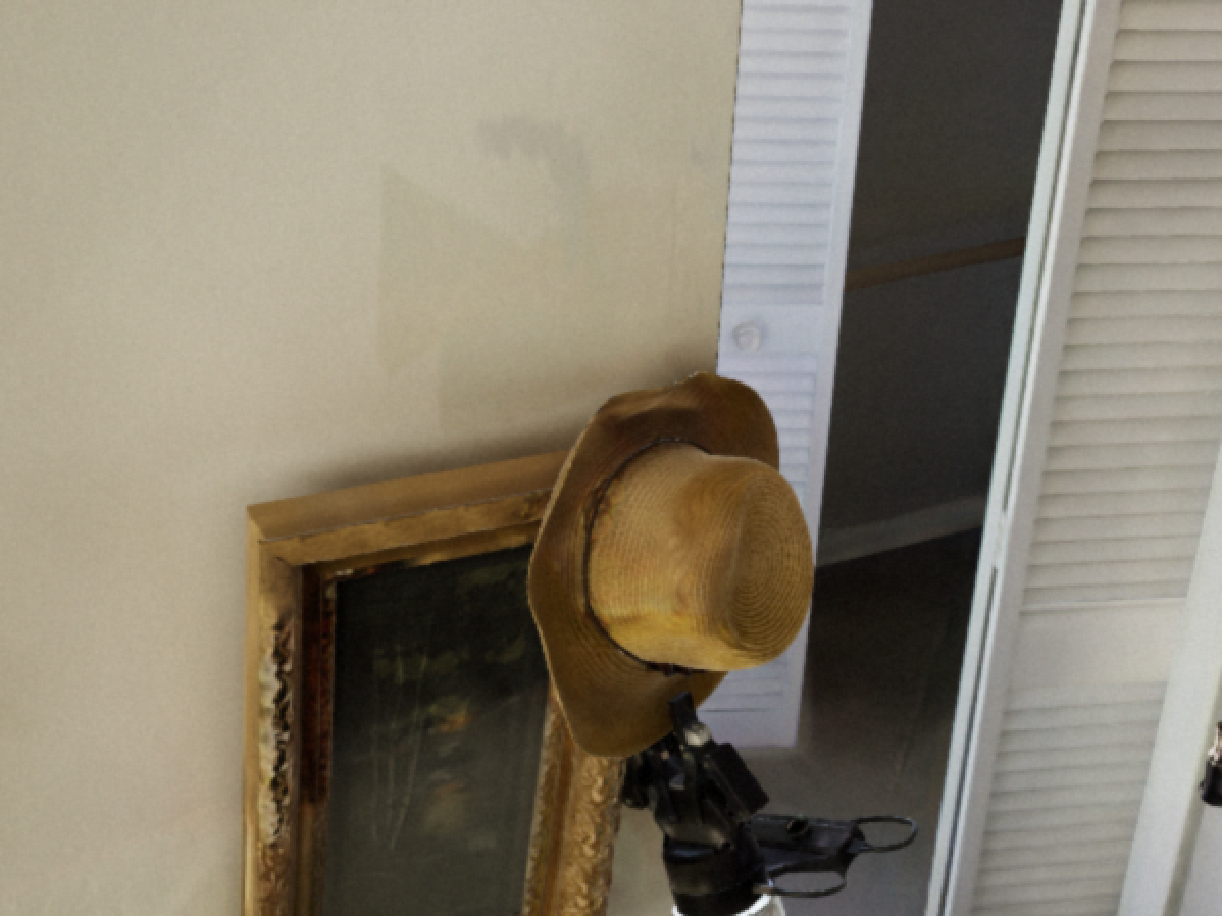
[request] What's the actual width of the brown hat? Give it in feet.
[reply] 0.7ft
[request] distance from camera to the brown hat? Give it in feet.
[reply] 5.1ft
